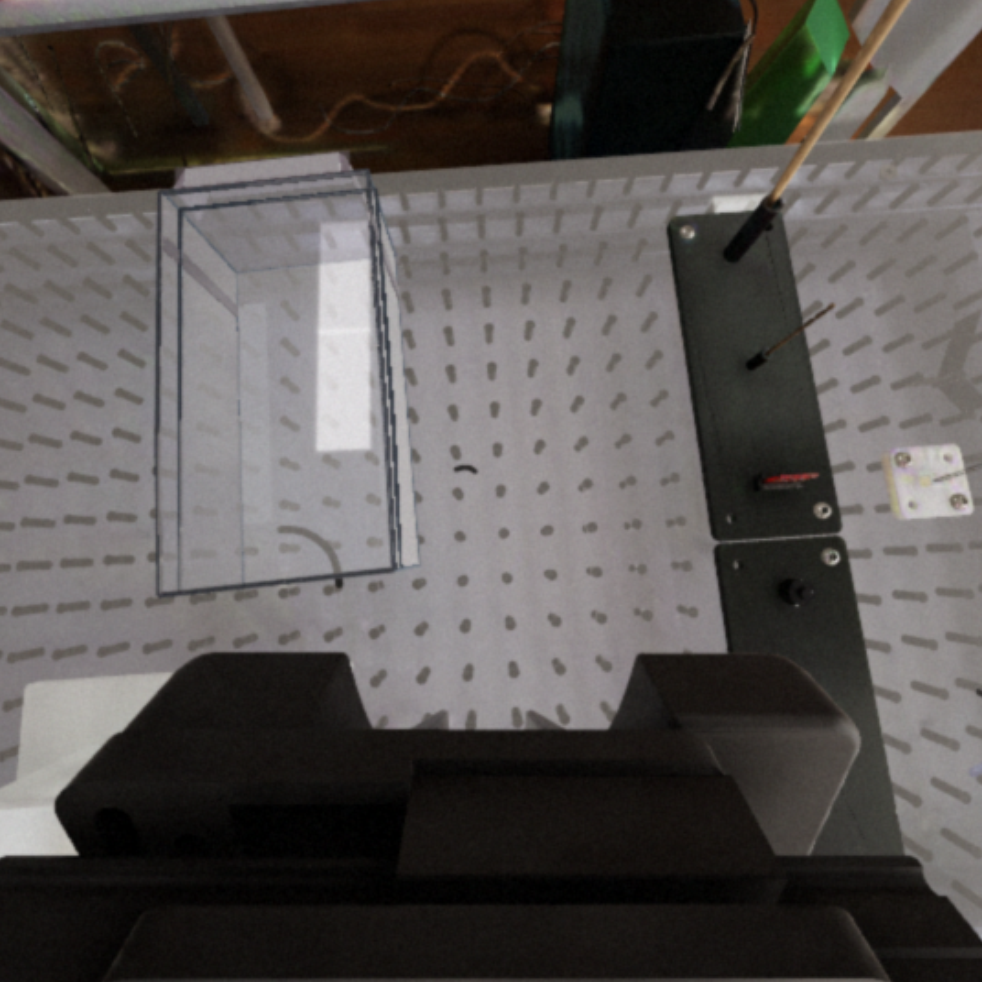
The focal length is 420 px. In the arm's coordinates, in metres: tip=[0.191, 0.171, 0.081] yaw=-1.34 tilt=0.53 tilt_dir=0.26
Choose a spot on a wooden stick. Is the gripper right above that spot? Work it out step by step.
Wooden stick: pixel (898, 8)
Spot straight below the gripper: (489, 663)
Gap right in the picture ~ 0.140 m
Gap up in the picture ~ 0.240 m
Picture right, in the arm's axes = (cos(yaw), sin(yaw)) = (cos(-1.34), sin(-1.34)) = (0.229, -0.973)
Picture up, in the arm's axes = (-sin(yaw), cos(yaw)) = (0.973, 0.229)
Move = gap right * picture right + gap up * picture up = 0.140 * (0.229, -0.973) + 0.240 * (0.973, 0.229) = (0.266, -0.081) m
Target = tip + move = (0.191, 0.171) + (0.266, -0.081) = (0.457, 0.090) m
Distance to move = sqrt(0.266**2 + (-0.081)**2) = 0.278 m
Lined up (within 0.02 m)? 0.278 >= 0.02, so no
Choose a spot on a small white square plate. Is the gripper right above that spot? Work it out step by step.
Small white square plate: pixel (920, 468)
Spot straight below the gripper: (489, 663)
Gap right in the picture ~ 0.240 m
Gap up in the picture ~ 0.105 m
Picture right, in the arm's axes = (cos(yaw), sin(yaw)) = (cos(-1.34), sin(-1.34)) = (0.229, -0.973)
Picture up, in the arm's axes = (-sin(yaw), cos(yaw)) = (0.973, 0.229)
Move = gap right * picture right + gap up * picture up = 0.240 * (0.229, -0.973) + 0.105 * (0.973, 0.229) = (0.157, -0.209) m
Target = tip + move = (0.191, 0.171) + (0.157, -0.209) = (0.348, -0.038) m
Distance to move = sqrt(0.157**2 + (-0.209)**2) = 0.261 m
Lined up (within 0.02 m)? 0.261 >= 0.02, so no
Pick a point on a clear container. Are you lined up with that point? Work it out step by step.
Clear container: pixel (266, 288)
Spot straight below the gripper: (489, 663)
Gap right in the picture ~ -0.137 m
Gap up in the picture ~ 0.220 m
Picture right, in the arm's axes = (cos(yaw), sin(yaw)) = (cos(-1.34), sin(-1.34)) = (0.229, -0.973)
Picture up, in the arm's axes = (-sin(yaw), cos(yaw)) = (0.973, 0.229)
Move = gap right * picture right + gap up * picture up = -0.137 * (0.229, -0.973) + 0.220 * (0.973, 0.229) = (0.183, 0.184) m
Target = tip + move = (0.191, 0.171) + (0.183, 0.184) = (0.374, 0.355) m
Distance to move = sqrt(0.183**2 + 0.184**2) = 0.260 m
Lined up (within 0.02 m)? 0.260 >= 0.02, so no
